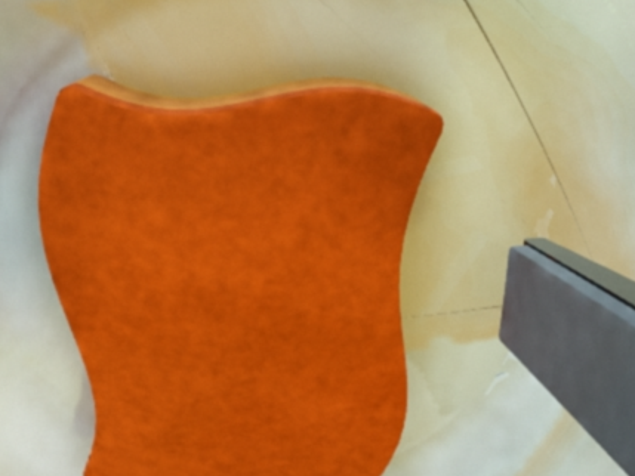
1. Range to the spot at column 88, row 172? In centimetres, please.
9.8 centimetres.
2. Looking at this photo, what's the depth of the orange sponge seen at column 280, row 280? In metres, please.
0.111 metres.
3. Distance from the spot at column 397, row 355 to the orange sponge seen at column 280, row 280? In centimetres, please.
3.2 centimetres.
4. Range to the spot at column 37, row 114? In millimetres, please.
112 millimetres.
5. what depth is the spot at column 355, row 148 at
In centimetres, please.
10.1 centimetres.
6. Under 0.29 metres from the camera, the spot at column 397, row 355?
Yes.
